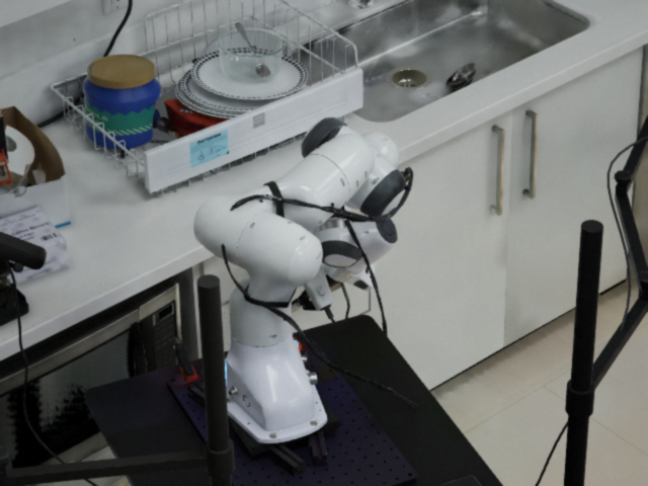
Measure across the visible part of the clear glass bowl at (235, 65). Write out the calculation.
True size ≈ 14.0 cm
Opposite edges: (219, 55), (282, 55)
Size in pixels = 282 − 219 = 63 px
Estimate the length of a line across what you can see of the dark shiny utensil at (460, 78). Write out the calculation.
True size ≈ 7.9 cm
Opposite edges: (449, 87), (475, 68)
Size in pixels = √((475 − 449)² + (87 − 68)²) = 32 px
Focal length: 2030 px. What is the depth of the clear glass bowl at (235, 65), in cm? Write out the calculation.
Distance from the camera = focal length × true size ÷ size in pixels = 2030 × 14.0 ÷ 63 = 451.1 cm
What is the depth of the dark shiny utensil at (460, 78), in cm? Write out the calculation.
Distance from the camera = focal length × true size ÷ size in pixels = 2030 × 7.9 ÷ 32 = 501.2 cm
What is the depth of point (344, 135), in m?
3.67
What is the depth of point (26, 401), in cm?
405.8
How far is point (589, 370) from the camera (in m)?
3.12
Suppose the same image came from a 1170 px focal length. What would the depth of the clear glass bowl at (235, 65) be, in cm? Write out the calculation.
Distance from the camera = focal length × true size ÷ size in pixels = 1170 × 14.0 ÷ 63 = 260.0 cm
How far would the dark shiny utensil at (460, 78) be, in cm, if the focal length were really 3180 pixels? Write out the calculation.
Distance from the camera = focal length × true size ÷ size in pixels = 3180 × 7.9 ÷ 32 = 785.1 cm
